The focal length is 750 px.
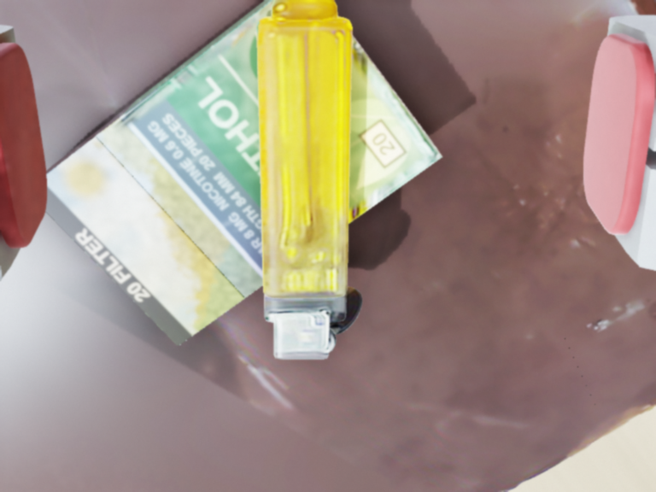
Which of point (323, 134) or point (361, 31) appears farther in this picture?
point (361, 31)

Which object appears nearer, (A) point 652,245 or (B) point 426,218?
(A) point 652,245

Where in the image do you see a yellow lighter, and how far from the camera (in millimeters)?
[298,98], 188 millimeters

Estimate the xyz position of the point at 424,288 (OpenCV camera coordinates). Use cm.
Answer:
(3.2, 1.4, 24.7)

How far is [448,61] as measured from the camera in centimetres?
22.1

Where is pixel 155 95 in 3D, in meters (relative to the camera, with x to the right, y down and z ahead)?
(-0.045, -0.039, 0.198)

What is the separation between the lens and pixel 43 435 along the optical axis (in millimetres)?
262

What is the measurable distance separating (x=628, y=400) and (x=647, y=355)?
18mm

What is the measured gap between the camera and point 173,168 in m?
0.205

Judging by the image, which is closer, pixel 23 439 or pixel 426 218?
pixel 426 218

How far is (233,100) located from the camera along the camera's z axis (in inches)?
7.83

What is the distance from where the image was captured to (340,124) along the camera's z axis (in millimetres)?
191

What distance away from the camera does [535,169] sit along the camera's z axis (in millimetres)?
233

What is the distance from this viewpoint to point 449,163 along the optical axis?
23.2 cm

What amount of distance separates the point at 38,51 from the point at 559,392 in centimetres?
20.0

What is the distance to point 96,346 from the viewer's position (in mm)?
251

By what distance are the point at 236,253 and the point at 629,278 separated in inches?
5.10

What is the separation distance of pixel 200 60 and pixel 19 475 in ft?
0.549
